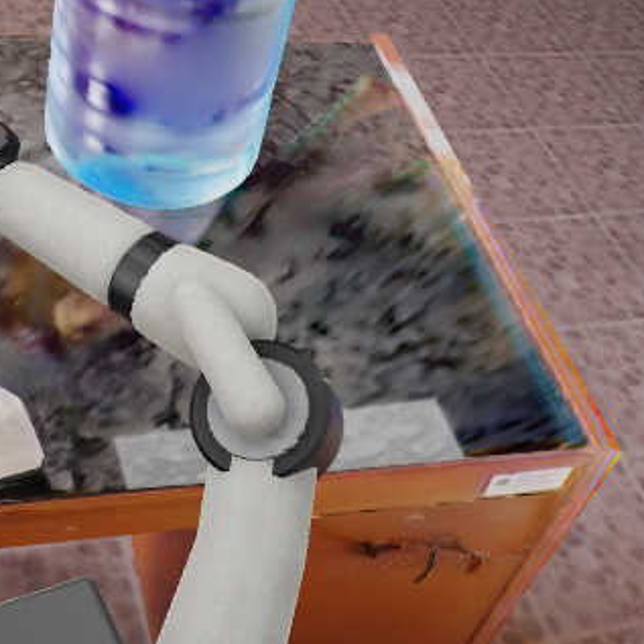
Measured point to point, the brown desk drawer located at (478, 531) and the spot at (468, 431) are 6 inches apart.
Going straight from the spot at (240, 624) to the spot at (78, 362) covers 21 inches.
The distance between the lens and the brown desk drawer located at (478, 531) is 50 inches.
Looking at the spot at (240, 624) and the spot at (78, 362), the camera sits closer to the spot at (240, 624).
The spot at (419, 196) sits 57 inches from the camera.
